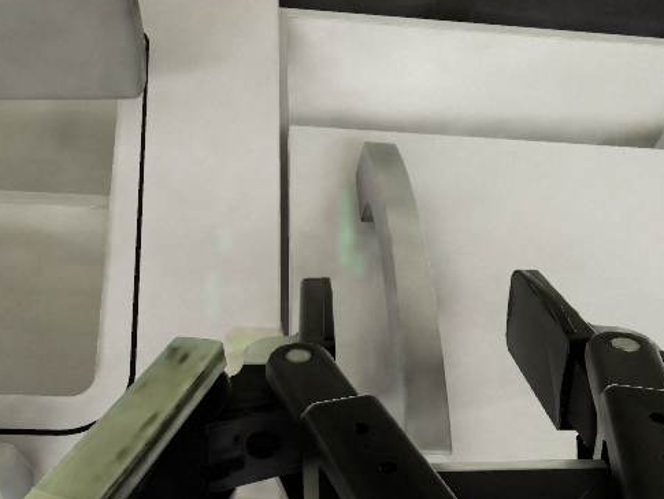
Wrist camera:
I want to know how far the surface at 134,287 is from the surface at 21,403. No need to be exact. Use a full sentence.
A straight line from the surface at 134,287 to the surface at 21,403 would be 5cm long.

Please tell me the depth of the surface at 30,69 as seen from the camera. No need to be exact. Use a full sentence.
From the lens, the surface at 30,69 is about 21cm away.

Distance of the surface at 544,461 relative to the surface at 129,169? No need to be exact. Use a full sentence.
The estimated distance from the surface at 544,461 to the surface at 129,169 is 19cm.

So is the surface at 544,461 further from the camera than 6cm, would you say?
yes

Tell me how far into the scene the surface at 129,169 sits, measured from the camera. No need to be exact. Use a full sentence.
The surface at 129,169 has a depth from the camera of 25cm.

